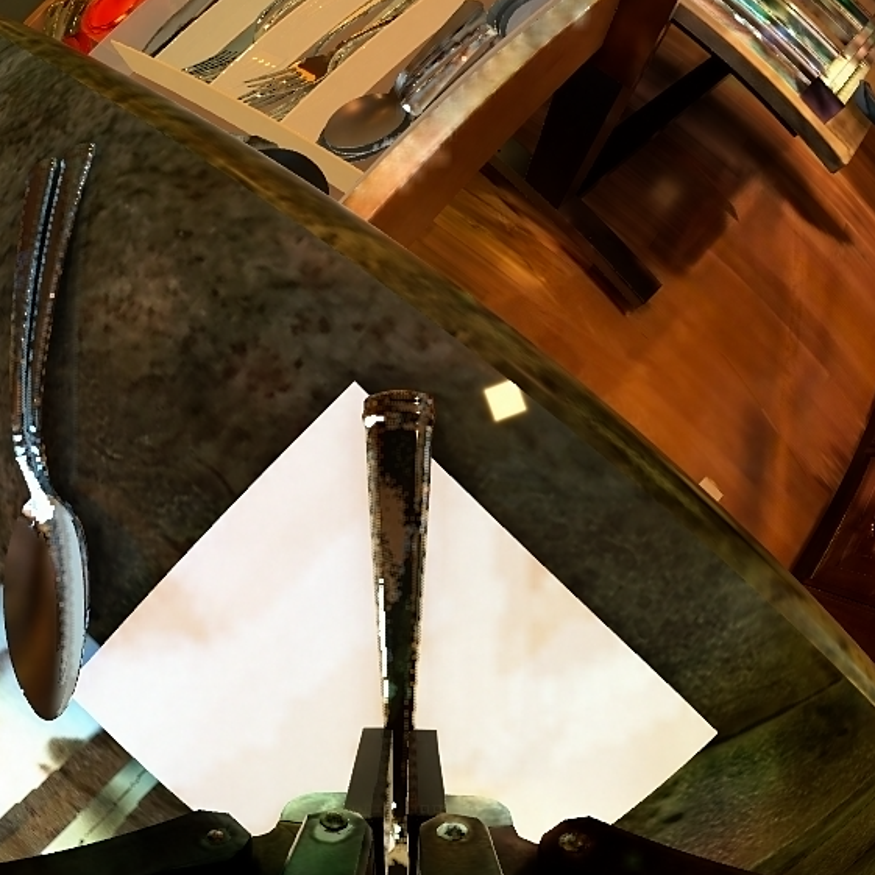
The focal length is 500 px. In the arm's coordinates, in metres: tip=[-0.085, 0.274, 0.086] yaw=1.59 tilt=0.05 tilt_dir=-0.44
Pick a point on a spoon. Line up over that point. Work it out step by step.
Spoon: pixel (61, 219)
Spot straight below the gripper: (403, 712)
Gap right in the image ≈ -0.121 m
Gap up in the image ≈ 0.154 m
Image right, in the arm's axes = (cos(yaw), sin(yaw)) = (cos(1.59), sin(1.59)) = (-0.019, 1.000)
Image up, in the arm's axes = (-sin(yaw), cos(yaw)) = (-1.000, -0.019)
Move = gap right · image right + gap up · image up = -0.121 · (-0.019, 1.000) + 0.154 · (-1.000, -0.019) = (-0.152, -0.124) m
Goal = tip + move = (-0.085, 0.274) + (-0.152, -0.124) = (-0.237, 0.150) m
Length of the move = √((-0.152)² + (-0.124)²) = 0.196 m
Lined up already (within 0.02 m)? 0.196 ≥ 0.02, so no
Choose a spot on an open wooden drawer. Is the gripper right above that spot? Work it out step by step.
Open wooden drawer: pixel (393, 201)
Spot straight below the gripper: (403, 712)
Gap right in the image ≈ -0.010 m
Gap up in the image ≈ 0.202 m
Image right, in the arm's axes = (cos(yaw), sin(yaw)) = (cos(1.59), sin(1.59)) = (-0.019, 1.000)
Image up, in the arm's axes = (-sin(yaw), cos(yaw)) = (-1.000, -0.019)
Move = gap right · image right + gap up · image up = -0.010 · (-0.019, 1.000) + 0.202 · (-1.000, -0.019) = (-0.202, -0.014) m
Goal = tip + move = (-0.085, 0.274) + (-0.202, -0.014) = (-0.287, 0.260) m
Length of the move = √((-0.202)² + (-0.014)²) = 0.202 m
Lined up (within 0.02 m)? 0.202 ≥ 0.02, so no
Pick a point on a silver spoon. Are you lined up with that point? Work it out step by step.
Silver spoon: pixel (39, 643)
Spot straight below the gripper: (403, 712)
Gap right in the image ≈ -0.114 m
Gap up in the image ≈ 0.014 m
Image right, in the arm's axes = (cos(yaw), sin(yaw)) = (cos(1.59), sin(1.59)) = (-0.019, 1.000)
Image up, in the arm's axes = (-sin(yaw), cos(yaw)) = (-1.000, -0.019)
Move = gap right · image right + gap up · image up = -0.114 · (-0.019, 1.000) + 0.014 · (-1.000, -0.019) = (-0.012, -0.114) m
Goal = tip + move = (-0.085, 0.274) + (-0.012, -0.114) = (-0.097, 0.160) m
Length of the move = √((-0.012)² + (-0.114)²) = 0.115 m
Lined up (within 0.02 m)? 0.115 ≥ 0.02, so no
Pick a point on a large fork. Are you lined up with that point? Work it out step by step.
Large fork: pixel (231, 53)
Spot straight below the gripper: (403, 712)
Gap right in the image ≈ -0.143 m
Gap up in the image ≈ 0.379 m
Image right, in the arm's axes = (cos(yaw), sin(yaw)) = (cos(1.59), sin(1.59)) = (-0.019, 1.000)
Image up, in the arm's axes = (-sin(yaw), cos(yaw)) = (-1.000, -0.019)
Move = gap right · image right + gap up · image up = -0.143 · (-0.019, 1.000) + 0.379 · (-1.000, -0.019) = (-0.376, -0.150) m
Goal = tip + move = (-0.085, 0.274) + (-0.376, -0.150) = (-0.461, 0.124) m
Length of the move = √((-0.376)² + (-0.150)²) = 0.405 m
Lined up (within 0.02 m)? 0.405 ≥ 0.02, so no
